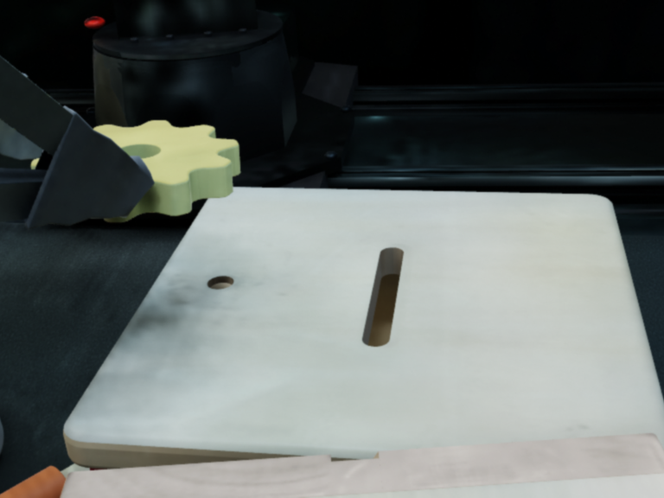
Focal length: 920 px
[request] Report the point-to-point distance between the surface at (530, 261) and the surface at (578, 477). (in cm) A rough figure will do.
[reply] 12 cm.
[request] Please tell me the depth of the surface at (263, 323) as seen from the camera. (in cm) A rough figure will do.
[reply] 27 cm.
[request] What's the camera depth reading for the surface at (592, 172)? (in cm) A rough figure will do.
[reply] 58 cm.
[request] Could you figure out which of the surface at (641, 451) and the surface at (530, 261) is farther away?
[reply] The surface at (530, 261).
